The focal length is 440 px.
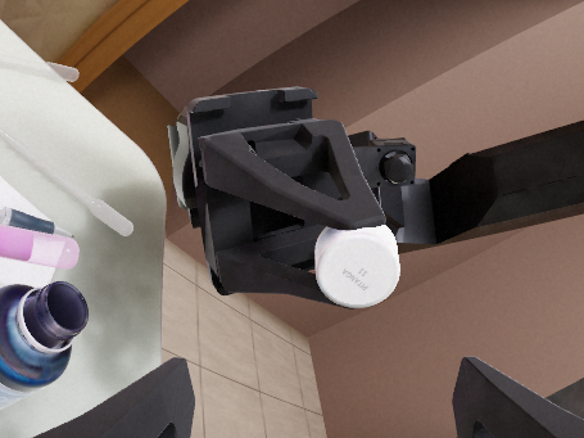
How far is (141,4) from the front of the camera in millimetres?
1159

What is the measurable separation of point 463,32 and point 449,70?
255 millimetres

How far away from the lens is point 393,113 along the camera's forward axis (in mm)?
1625

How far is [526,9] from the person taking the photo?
57.72 inches

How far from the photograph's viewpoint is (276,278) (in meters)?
0.171

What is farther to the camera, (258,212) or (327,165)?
(258,212)

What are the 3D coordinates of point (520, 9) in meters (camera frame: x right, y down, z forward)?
(0.934, -0.877, 1.488)

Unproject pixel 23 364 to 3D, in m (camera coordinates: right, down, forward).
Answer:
(-0.110, 0.058, 0.147)

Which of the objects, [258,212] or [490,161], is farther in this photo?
[490,161]

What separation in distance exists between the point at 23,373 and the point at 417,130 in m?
1.721

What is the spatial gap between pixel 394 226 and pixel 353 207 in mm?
338

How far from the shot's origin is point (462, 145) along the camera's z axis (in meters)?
1.783

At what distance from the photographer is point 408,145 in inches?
9.86

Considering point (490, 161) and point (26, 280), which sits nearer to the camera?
point (26, 280)

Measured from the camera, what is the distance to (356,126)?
1.647 m

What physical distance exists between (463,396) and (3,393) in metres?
0.184

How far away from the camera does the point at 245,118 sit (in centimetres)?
20.9

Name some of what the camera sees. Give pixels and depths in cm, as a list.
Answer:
- clear pipette (58, 70): 35.2 cm
